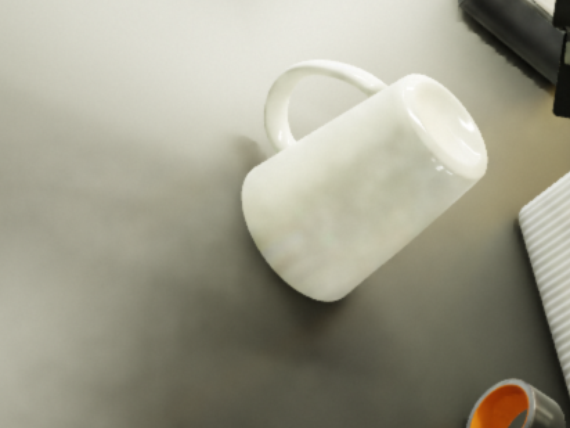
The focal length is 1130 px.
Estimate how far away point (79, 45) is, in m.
0.567
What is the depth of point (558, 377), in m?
0.692
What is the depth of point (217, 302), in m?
0.529
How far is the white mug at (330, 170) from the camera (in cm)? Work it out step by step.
Physical span ≈ 11.8 cm
Edge pixels: (253, 238), (434, 80)
Apparent span = √((434 - 253)² + (238 - 80)²) = 240 px
Distance from the camera = focal length · physical span / apparent span = 1130 · 11.8 / 240 = 55.6 cm
